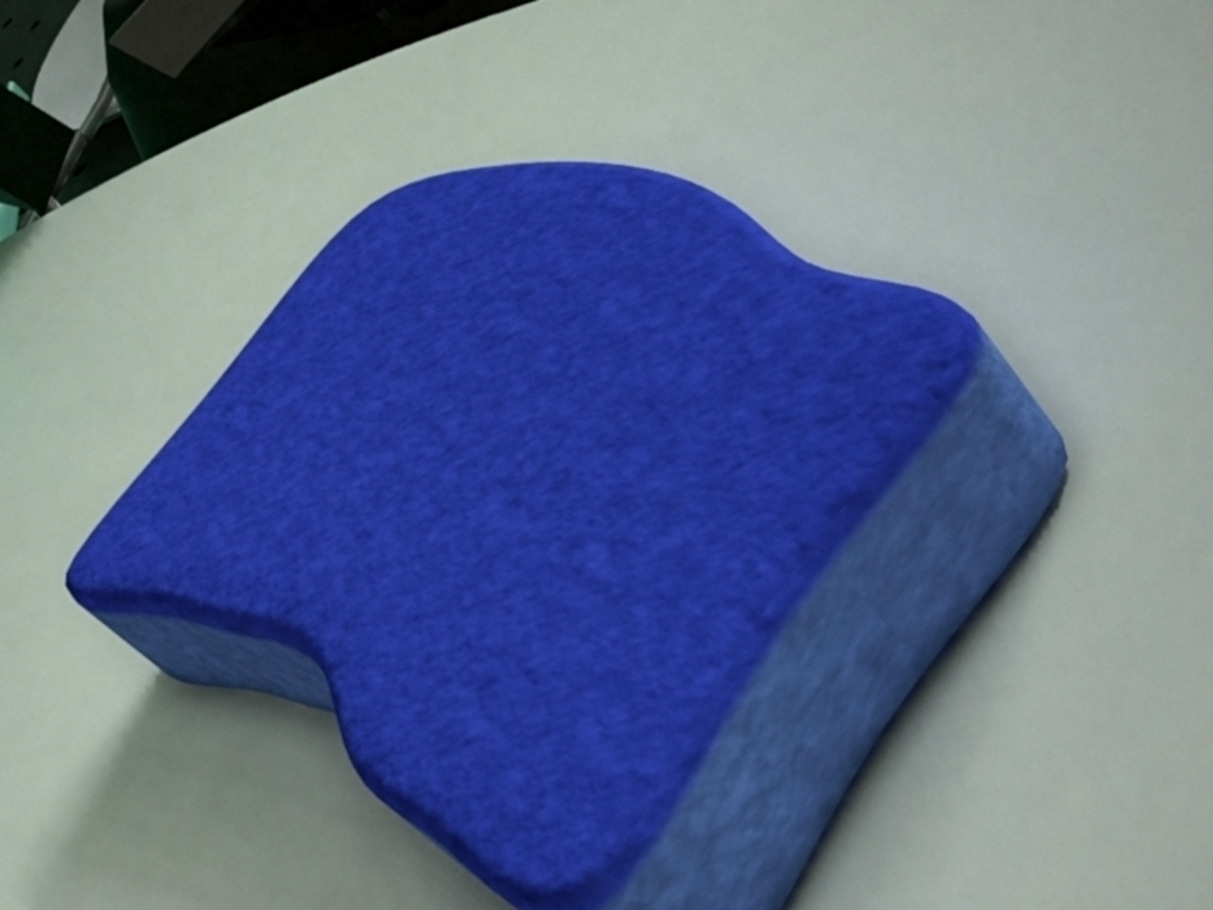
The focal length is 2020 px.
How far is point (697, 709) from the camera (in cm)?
15.3
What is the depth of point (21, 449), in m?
0.326
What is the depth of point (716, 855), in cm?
15.5
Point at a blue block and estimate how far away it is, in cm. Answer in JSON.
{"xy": [590, 531], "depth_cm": 17.5}
